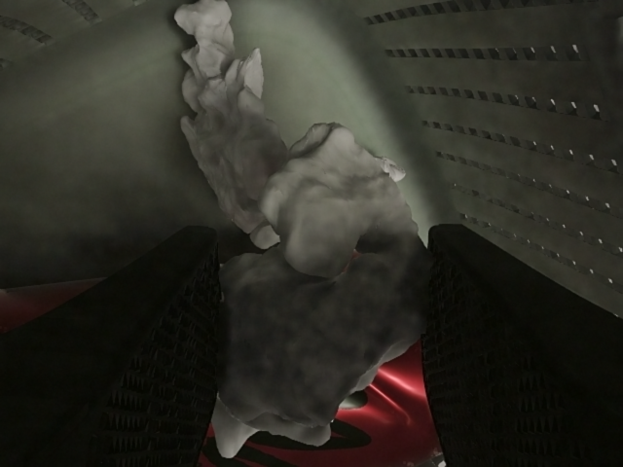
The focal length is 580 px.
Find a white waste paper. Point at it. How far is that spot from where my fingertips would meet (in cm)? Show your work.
Where the fingertips would meet: at (320, 290), depth ≈ 9.1 cm
White waste paper: at (290, 364), depth ≈ 7.5 cm
Ahead = object depth - fingertip depth = 7.5 - 9.1 = -1.6 cm
Right of the fingertips ≈ -0.4 cm
Down from the fingertips ≈ 0.8 cm
Distance = √(ahead² + right² + down²) = √((-1.6)² + (-0.4)² + 0.8²) = 1.8 cm
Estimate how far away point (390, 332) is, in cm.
7.7
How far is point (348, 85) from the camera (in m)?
0.154
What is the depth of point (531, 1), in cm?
9.0
